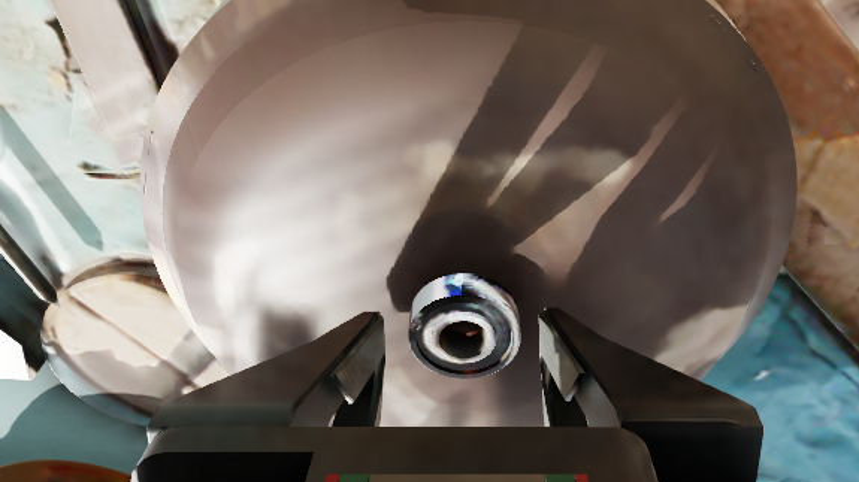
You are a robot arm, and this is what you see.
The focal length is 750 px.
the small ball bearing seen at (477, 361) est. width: 1.1 inches
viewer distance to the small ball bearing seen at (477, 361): 7.5 inches
